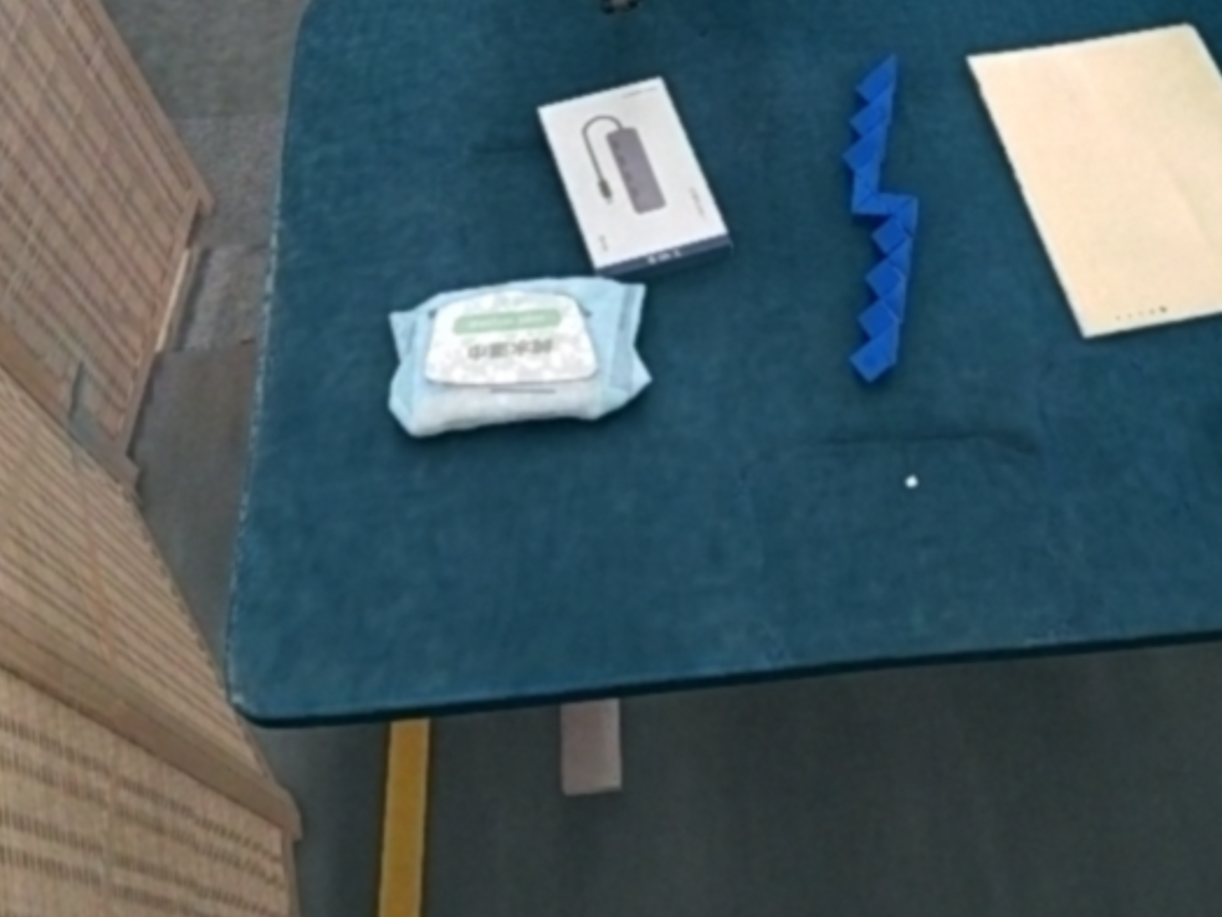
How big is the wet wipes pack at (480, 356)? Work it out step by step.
Real span ≈ 17.5 cm
Endpoints: (398, 365), (632, 342)
Span in the image = √((632 − 398)² + (365 − 342)²) = 235 px
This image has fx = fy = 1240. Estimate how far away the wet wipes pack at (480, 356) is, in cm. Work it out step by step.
Distance = focal length × real span ÷ span in the image = 1240 × 17.5 ÷ 235 = 92.3 cm
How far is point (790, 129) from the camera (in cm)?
108.2
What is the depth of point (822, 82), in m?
1.110
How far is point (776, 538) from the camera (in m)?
0.881
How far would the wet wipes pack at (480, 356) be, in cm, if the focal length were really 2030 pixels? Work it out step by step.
Distance = focal length × real span ÷ span in the image = 2030 × 17.5 ÷ 235 = 151.2 cm
